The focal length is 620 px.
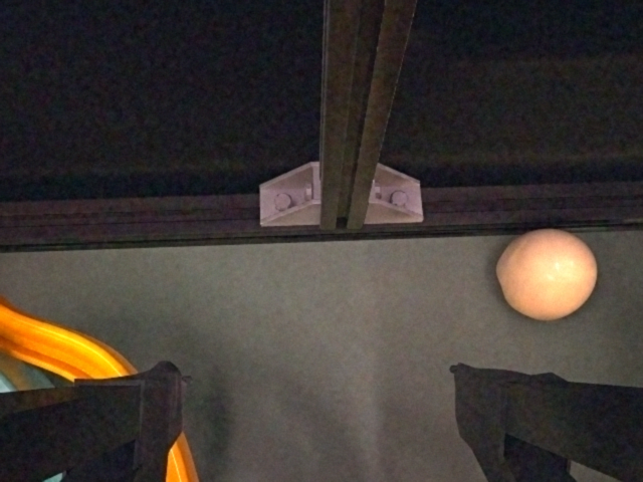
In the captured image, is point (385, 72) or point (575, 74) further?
point (575, 74)

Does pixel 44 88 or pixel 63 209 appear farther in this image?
pixel 63 209

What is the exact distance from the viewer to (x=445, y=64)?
21.2 centimetres

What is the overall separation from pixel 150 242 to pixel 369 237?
107mm

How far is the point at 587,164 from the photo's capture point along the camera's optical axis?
1.021 ft

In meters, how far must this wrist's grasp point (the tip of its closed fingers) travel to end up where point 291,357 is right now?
0.149

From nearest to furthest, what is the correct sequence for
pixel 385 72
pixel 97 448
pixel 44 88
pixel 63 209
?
pixel 97 448 → pixel 385 72 → pixel 44 88 → pixel 63 209

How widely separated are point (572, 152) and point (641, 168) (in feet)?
0.196

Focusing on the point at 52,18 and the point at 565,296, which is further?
the point at 565,296

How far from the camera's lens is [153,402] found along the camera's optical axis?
0.124m

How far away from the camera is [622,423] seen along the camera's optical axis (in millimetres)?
79

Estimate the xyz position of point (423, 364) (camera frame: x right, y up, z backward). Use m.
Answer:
(0.048, -0.058, -0.295)

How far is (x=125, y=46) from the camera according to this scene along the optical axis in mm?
195

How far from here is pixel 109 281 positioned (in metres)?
0.304

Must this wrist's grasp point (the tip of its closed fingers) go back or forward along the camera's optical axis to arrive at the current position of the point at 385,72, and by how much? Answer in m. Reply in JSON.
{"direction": "forward", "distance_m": 0.020}

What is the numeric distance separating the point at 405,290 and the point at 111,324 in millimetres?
142

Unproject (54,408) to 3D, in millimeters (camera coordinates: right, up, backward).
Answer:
(-37, -23, -86)

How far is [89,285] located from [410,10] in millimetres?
220

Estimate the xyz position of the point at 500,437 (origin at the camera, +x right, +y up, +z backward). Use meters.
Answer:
(0.035, -0.038, -0.121)

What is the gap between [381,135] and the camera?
0.666 ft

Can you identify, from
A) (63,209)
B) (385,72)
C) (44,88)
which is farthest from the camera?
(63,209)

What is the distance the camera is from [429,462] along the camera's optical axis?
0.282 m

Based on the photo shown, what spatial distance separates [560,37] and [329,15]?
9.3cm

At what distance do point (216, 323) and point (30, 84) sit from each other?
5.33 inches

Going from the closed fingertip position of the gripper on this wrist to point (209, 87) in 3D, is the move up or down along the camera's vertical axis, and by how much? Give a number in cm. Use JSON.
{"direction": "up", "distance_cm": 8.8}

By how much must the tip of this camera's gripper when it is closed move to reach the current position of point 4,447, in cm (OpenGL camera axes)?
(-3.7, 1.0, 7.4)

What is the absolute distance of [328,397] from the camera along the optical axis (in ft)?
0.950
